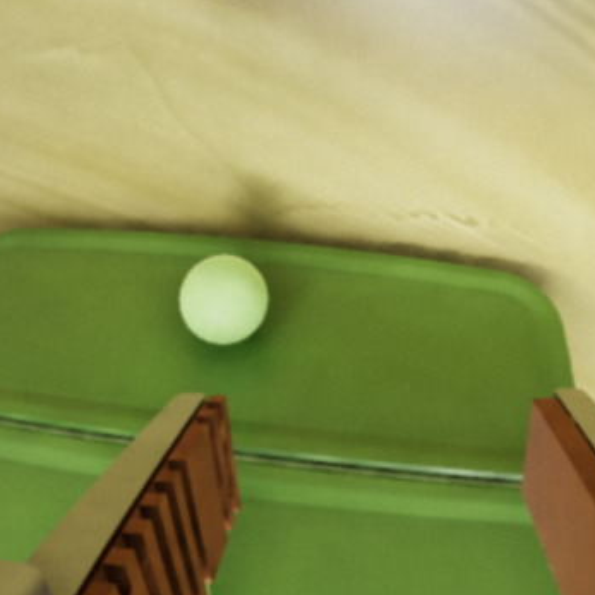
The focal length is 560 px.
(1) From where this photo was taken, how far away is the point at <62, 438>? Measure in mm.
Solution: approximately 122 millimetres
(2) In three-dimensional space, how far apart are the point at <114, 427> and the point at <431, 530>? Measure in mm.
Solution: approximately 77 millimetres
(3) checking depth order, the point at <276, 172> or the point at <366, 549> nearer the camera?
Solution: the point at <366, 549>
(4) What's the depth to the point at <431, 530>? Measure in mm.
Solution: approximately 109 millimetres
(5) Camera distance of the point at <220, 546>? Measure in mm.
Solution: approximately 60 millimetres
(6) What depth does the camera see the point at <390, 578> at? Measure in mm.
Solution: approximately 102 millimetres
